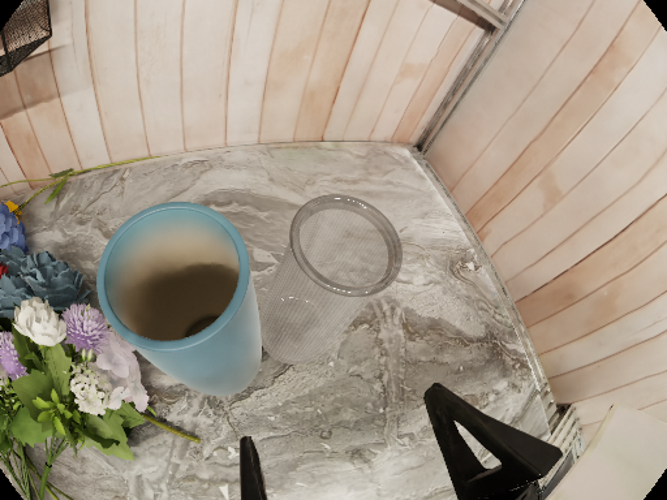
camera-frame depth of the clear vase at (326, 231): 196 mm
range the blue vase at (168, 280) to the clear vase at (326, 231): 119 mm
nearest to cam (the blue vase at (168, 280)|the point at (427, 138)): The blue vase at (168, 280)
